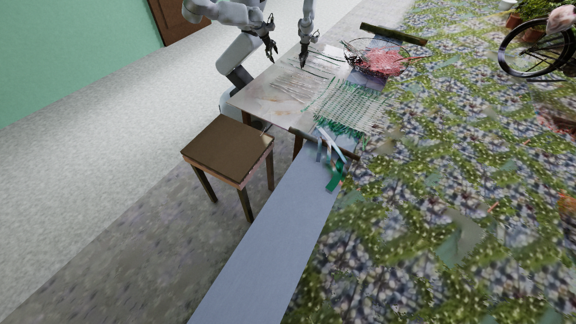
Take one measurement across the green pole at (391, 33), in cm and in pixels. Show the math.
True size ≈ 54.6 cm
Opposite edges: (360, 25), (426, 44)
Size in pixels = √((426 − 360)² + (44 − 25)²) = 69 px
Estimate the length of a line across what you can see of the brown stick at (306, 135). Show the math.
True size ≈ 16.4 cm
Opposite edges: (288, 128), (317, 140)
Size in pixels = √((317 − 288)² + (140 − 128)²) = 31 px
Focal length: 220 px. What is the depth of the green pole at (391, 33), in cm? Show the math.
Distance from the camera = focal length × true size ÷ size in pixels = 220 × 54.6 ÷ 69 = 174.1 cm
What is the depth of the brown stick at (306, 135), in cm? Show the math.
Distance from the camera = focal length × true size ÷ size in pixels = 220 × 16.4 ÷ 31 = 116.4 cm
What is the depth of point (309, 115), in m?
1.391
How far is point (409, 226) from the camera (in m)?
1.619
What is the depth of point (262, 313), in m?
0.682
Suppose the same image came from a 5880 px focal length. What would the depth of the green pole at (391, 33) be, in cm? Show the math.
Distance from the camera = focal length × true size ÷ size in pixels = 5880 × 54.6 ÷ 69 = 4652.9 cm
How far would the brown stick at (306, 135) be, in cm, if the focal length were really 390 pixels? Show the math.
Distance from the camera = focal length × true size ÷ size in pixels = 390 × 16.4 ÷ 31 = 206.3 cm
